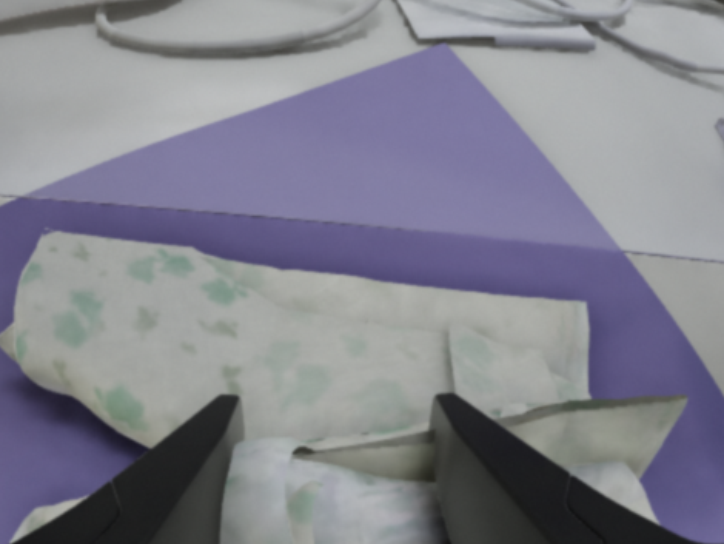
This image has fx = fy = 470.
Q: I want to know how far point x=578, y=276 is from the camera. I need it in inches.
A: It's about 6.6in away.
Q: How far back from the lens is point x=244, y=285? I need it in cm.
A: The camera is 14.7cm from point x=244, y=285.
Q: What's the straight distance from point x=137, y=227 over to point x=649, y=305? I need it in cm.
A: Just about 20.3cm.
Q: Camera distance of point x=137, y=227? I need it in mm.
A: 164mm, roughly.
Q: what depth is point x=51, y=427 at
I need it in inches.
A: Roughly 4.8in.
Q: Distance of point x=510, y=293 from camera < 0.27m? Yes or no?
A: Yes
